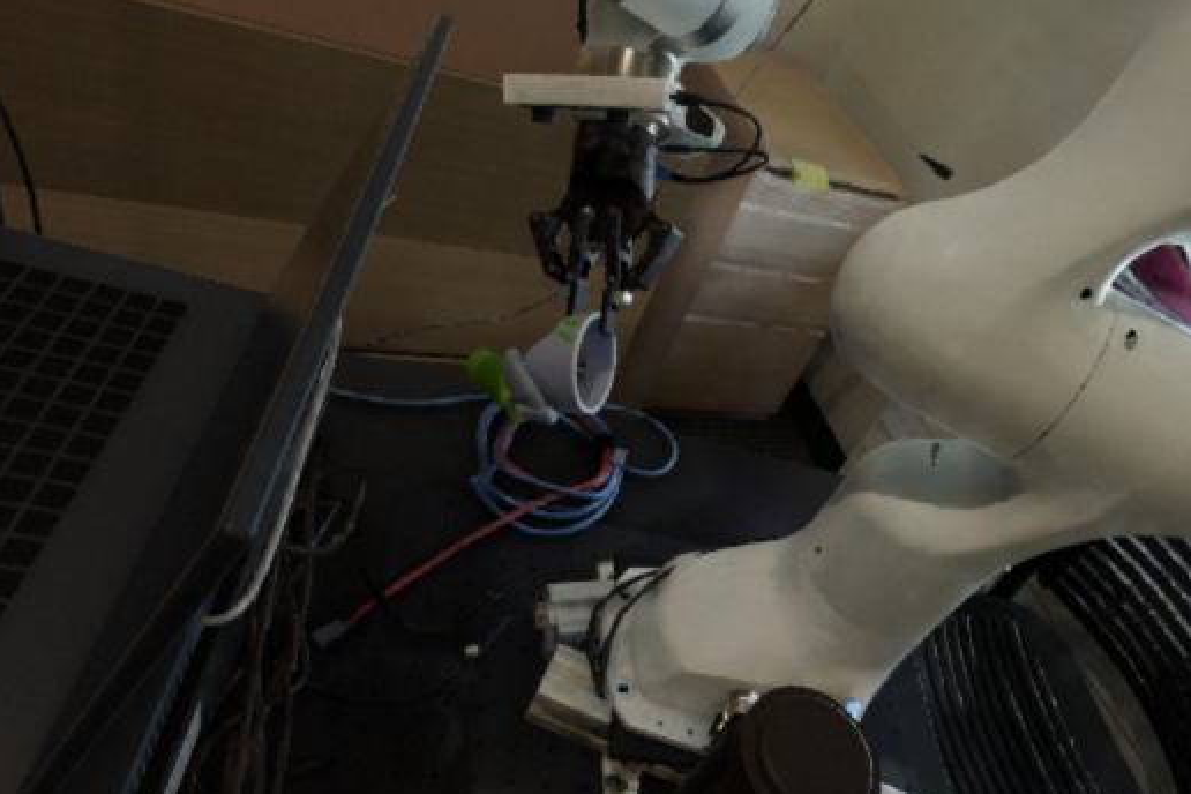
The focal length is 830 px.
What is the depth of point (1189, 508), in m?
0.424
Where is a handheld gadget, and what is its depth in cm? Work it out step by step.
Pixel: (550, 384)
Endpoints: (489, 398), (616, 351)
Apparent span = √((616 - 489)² + (398 - 351)²) = 135 px
Actual span ≈ 11.9 cm
Depth = focal length · actual span / apparent span = 830 · 11.9 / 135 = 73.2 cm
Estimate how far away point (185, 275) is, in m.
0.599
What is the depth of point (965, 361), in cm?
40.8
